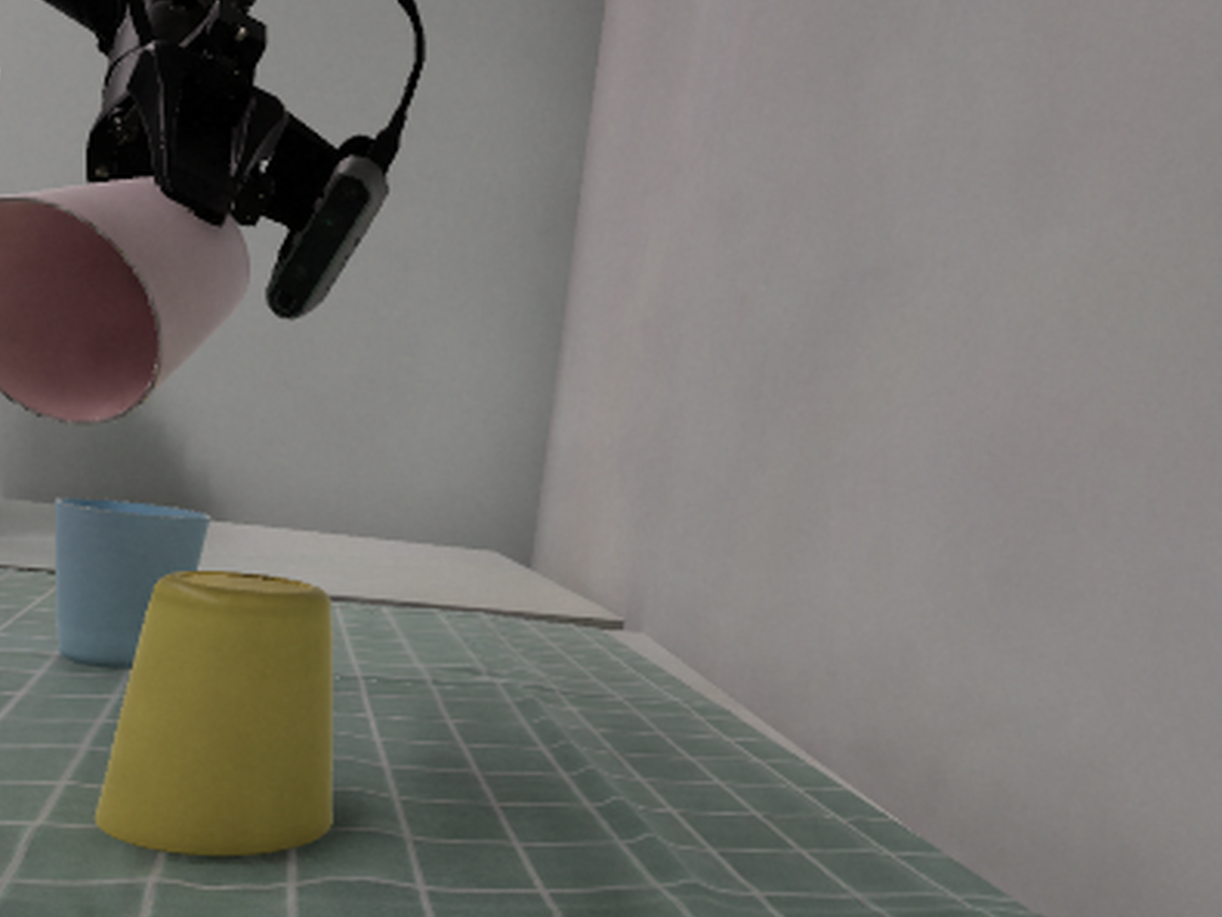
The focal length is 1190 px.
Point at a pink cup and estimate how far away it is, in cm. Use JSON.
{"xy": [94, 279], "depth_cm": 44.5}
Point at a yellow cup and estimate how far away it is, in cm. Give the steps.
Location: (208, 656)
Endpoints: (214, 571), (214, 854)
Size in the image = 854 - 571 = 283 px
Real size ≈ 9.6 cm
Depth = focal length * real size / size in the image = 1190 * 9.6 / 283 = 40.4 cm
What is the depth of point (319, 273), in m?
0.549
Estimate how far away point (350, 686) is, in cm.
65.2
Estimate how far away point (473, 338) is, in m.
1.661
